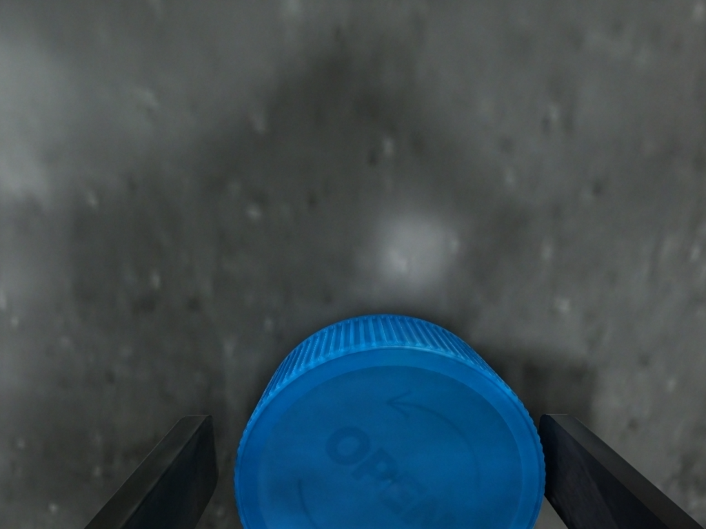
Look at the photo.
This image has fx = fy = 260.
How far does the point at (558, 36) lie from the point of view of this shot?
2.5 in

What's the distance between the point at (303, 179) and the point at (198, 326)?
2.0 in

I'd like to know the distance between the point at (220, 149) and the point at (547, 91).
3.3 in

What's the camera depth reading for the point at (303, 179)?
2.7 in

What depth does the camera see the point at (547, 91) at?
2.6 in

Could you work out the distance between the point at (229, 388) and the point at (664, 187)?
5.1 in

